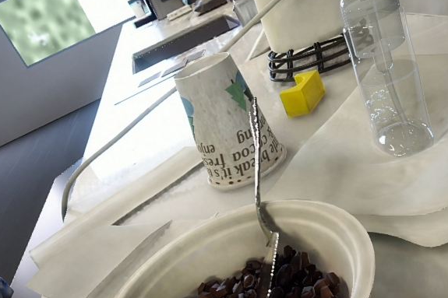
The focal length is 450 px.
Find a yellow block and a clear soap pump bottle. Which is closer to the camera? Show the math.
Yellow block: at (312, 89), depth ≈ 55.7 cm
Clear soap pump bottle: at (405, 127), depth ≈ 36.6 cm
Compare the depths: 36.6 < 55.7
Closer to the camera: clear soap pump bottle
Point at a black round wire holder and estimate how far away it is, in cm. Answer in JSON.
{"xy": [291, 57], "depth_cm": 65.2}
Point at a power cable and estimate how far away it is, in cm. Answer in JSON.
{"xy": [98, 154], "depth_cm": 59.2}
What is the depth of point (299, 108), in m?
0.549
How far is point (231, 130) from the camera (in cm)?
43.2
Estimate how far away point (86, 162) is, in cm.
59.1
